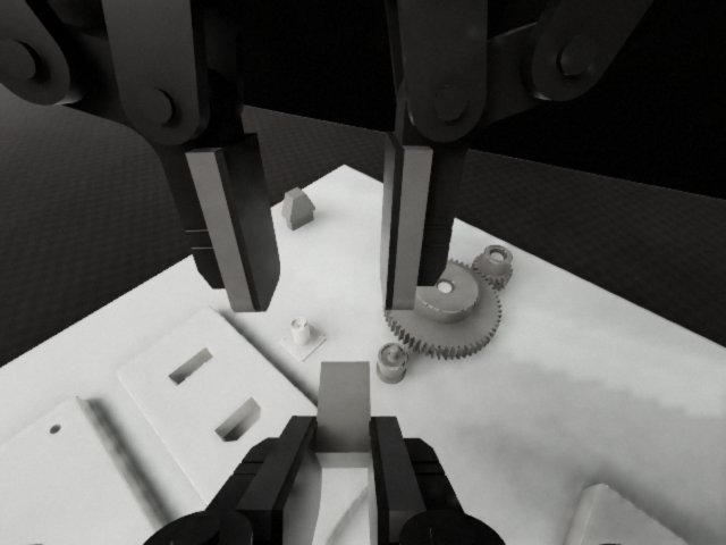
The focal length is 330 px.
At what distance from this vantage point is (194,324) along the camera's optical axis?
0.166 meters

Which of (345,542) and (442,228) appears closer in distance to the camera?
(442,228)

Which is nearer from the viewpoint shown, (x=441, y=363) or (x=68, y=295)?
(x=441, y=363)

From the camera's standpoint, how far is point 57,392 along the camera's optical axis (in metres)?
0.151

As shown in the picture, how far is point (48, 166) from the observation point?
28.7cm

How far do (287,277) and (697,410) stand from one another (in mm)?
212

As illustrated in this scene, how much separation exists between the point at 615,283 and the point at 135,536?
0.268 meters

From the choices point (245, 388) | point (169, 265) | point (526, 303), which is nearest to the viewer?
point (245, 388)

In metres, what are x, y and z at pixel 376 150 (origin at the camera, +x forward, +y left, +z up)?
(0.307, -0.012, 0.115)

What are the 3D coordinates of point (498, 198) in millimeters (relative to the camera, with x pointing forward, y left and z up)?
(260, -108, 59)

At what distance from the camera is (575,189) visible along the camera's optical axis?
0.268 m

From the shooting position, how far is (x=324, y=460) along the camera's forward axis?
75 mm

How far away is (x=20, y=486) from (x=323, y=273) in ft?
0.497

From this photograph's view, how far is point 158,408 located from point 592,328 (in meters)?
0.216

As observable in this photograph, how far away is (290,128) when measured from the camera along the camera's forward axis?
334mm

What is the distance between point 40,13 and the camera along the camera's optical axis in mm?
47

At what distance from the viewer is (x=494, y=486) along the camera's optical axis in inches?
5.03
